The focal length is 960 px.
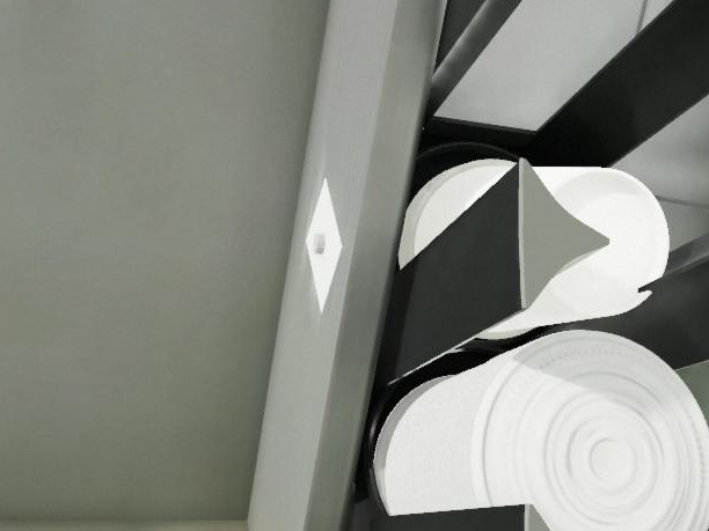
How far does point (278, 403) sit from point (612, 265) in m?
0.228

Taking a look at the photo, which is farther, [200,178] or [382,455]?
[200,178]

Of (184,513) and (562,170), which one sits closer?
(562,170)

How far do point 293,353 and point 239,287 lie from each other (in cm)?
5.8

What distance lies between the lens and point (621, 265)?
1.201ft

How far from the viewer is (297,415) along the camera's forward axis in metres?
0.481

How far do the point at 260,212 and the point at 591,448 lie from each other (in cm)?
24.9

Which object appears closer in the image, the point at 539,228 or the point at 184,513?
the point at 539,228

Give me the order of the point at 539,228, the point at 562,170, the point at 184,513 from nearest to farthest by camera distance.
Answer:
the point at 539,228, the point at 562,170, the point at 184,513

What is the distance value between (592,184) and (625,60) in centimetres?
8.9

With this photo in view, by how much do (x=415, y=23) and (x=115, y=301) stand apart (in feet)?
0.791

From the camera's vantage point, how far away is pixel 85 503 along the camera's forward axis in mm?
563

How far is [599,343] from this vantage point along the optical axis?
35.4 cm

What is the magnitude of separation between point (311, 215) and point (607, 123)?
155 mm

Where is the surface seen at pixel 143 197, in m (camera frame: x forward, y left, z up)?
(0.507, 0.109, 0.036)

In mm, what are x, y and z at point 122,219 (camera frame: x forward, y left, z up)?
(509, 120, 24)

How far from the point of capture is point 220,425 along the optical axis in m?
0.564

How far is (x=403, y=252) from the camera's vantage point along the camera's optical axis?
0.469 meters

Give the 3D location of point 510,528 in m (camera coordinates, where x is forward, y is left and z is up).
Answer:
(0.290, -0.047, -0.079)

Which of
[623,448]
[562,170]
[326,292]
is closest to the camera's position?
[623,448]

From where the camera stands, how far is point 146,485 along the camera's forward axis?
1.862ft

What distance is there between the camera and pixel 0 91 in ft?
1.555

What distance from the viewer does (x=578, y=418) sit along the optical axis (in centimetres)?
33.7
